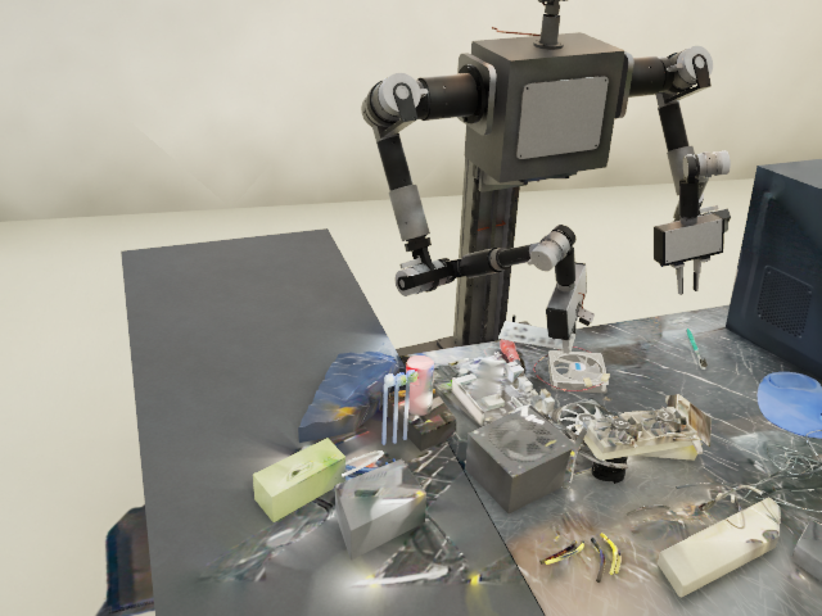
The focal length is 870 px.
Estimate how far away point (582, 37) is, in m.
2.064
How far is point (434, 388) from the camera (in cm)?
189.2
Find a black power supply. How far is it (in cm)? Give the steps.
Position in the image: (522, 454)
Edges: (523, 407), (555, 490)
Apparent span = sqrt((555 - 523)^2 + (490 - 407)^2) = 89 px
Actual span ≈ 17.2 cm
Depth = focal length * actual span / apparent span = 870 * 17.2 / 89 = 168.1 cm
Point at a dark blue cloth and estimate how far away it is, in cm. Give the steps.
Position in the image: (349, 374)
Edges: (319, 385), (374, 414)
Apparent span = sqrt((374 - 319)^2 + (414 - 385)^2) = 62 px
Actual span ≈ 13.0 cm
Depth = focal length * actual span / apparent span = 870 * 13.0 / 62 = 182.4 cm
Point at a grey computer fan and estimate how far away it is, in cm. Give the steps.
Position in the image: (560, 381)
Edges: (549, 370), (606, 373)
Apparent span = sqrt((606 - 549)^2 + (373 - 370)^2) = 57 px
Actual span ≈ 12.3 cm
Depth = focal length * actual span / apparent span = 870 * 12.3 / 57 = 187.7 cm
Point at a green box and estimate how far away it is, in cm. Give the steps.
Position in the image: (281, 484)
Edges: (256, 501), (345, 457)
Apparent span = sqrt((345 - 256)^2 + (501 - 457)^2) = 99 px
Actual span ≈ 17.6 cm
Depth = focal length * actual span / apparent span = 870 * 17.6 / 99 = 154.7 cm
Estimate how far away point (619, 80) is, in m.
2.006
